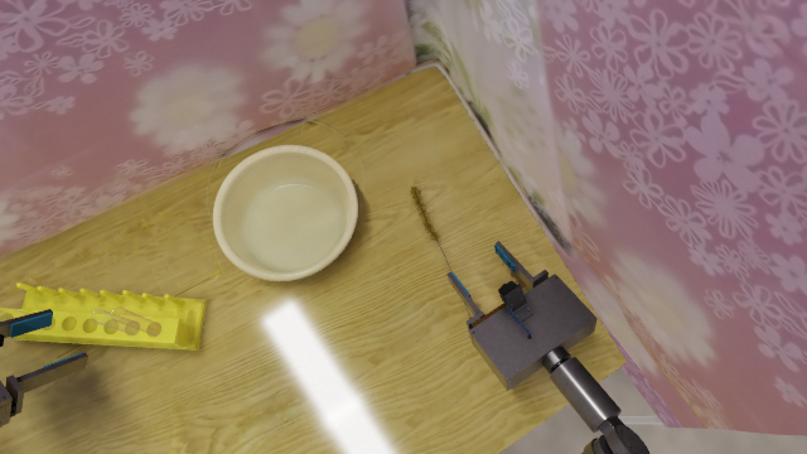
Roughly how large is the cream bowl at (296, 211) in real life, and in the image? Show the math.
True span ~ 22.8 cm
Opposite edges: (213, 213), (357, 213)
Span in the image = 357 - 213 = 144 px
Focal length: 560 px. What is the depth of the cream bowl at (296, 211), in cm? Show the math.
Depth = focal length * true span / span in the image = 560 * 22.8 / 144 = 88.7 cm
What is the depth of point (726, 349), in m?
0.670
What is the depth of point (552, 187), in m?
0.859
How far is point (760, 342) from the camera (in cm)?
60.5
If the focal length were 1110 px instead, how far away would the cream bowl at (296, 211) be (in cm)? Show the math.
Depth = focal length * true span / span in the image = 1110 * 22.8 / 144 = 175.8 cm
